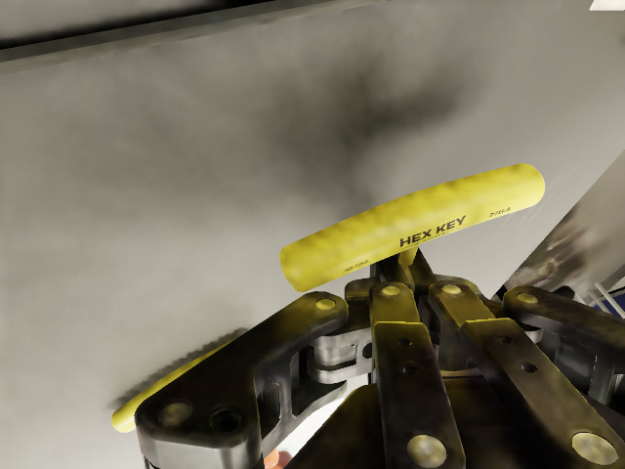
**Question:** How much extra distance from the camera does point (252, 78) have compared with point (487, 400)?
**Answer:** 2.0 cm.

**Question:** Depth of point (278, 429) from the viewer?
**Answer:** 10.8 cm.

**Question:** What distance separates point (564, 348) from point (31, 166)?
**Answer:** 13.7 cm.

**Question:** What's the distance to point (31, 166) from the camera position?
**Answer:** 10.6 cm.

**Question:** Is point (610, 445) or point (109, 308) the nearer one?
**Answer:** Point (610, 445).

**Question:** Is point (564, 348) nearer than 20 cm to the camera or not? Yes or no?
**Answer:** Yes.

